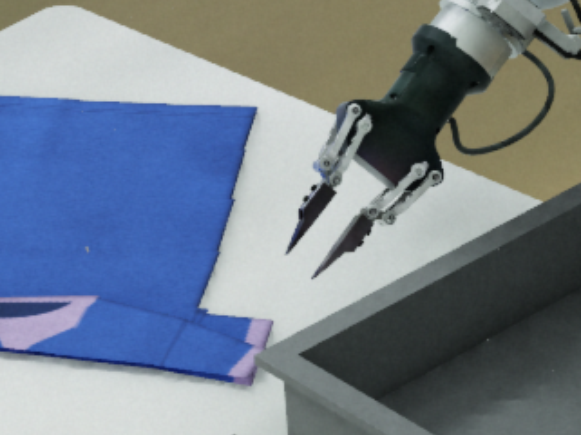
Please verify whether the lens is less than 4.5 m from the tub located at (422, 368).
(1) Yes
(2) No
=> 1
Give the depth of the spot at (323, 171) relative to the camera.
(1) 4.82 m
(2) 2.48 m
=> 2
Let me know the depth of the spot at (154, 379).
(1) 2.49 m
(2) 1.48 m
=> 1
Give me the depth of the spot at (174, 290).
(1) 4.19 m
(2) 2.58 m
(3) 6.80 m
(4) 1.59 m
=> 2
